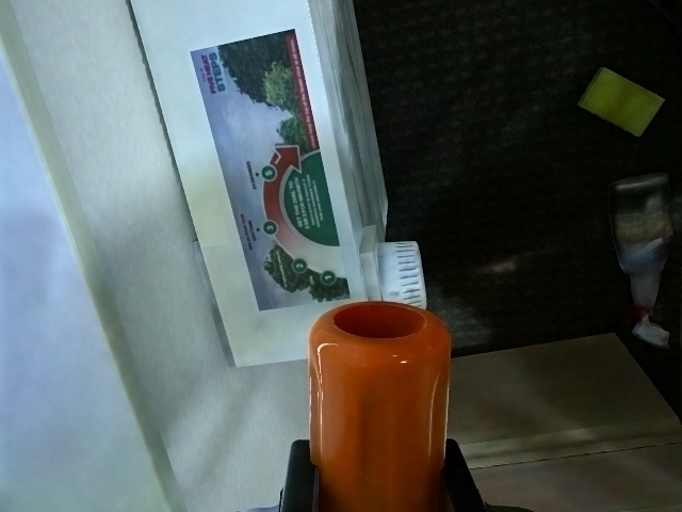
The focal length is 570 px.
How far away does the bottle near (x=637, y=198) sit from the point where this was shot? 95.3 centimetres.
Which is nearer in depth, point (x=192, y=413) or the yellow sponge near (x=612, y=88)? Point (x=192, y=413).
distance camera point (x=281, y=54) 39.8 centimetres.
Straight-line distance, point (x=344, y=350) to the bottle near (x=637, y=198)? 98.0 centimetres.
